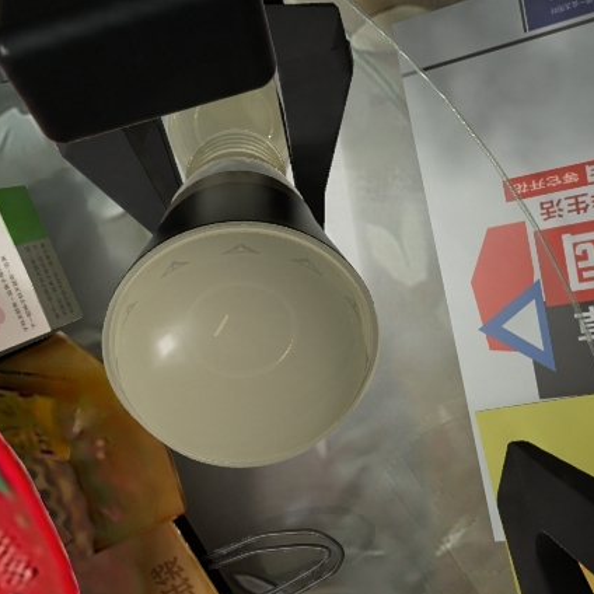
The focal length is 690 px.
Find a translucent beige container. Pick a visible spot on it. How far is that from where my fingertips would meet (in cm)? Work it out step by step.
Where the fingertips would meet: pixel (237, 479), depth ≈ 11.5 cm
Translucent beige container: pixel (238, 352), depth ≈ 12.5 cm
Forward = object depth − fingertip depth = 12.5 − 11.5 = 1.0 cm
Right of the fingertips ≈ 0.0 cm
Down from the fingertips ≈ -2.1 cm
Distance = √(forward² + right² + down²) = √(1.0² + 0.0² + (-2.1)²) = 2.3 cm
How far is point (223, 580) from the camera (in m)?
0.435
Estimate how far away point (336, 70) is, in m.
0.178
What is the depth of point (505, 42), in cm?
32.4
